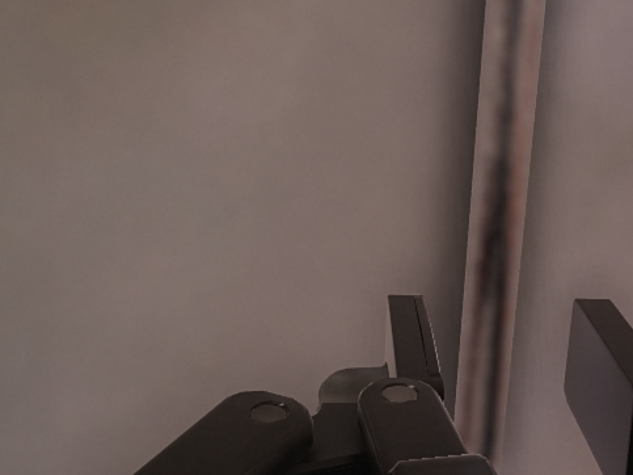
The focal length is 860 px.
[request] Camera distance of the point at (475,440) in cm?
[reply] 19.0
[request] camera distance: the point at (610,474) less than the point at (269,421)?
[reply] No.
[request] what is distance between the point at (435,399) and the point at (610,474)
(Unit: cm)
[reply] 4.1
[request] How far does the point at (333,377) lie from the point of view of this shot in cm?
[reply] 13.8
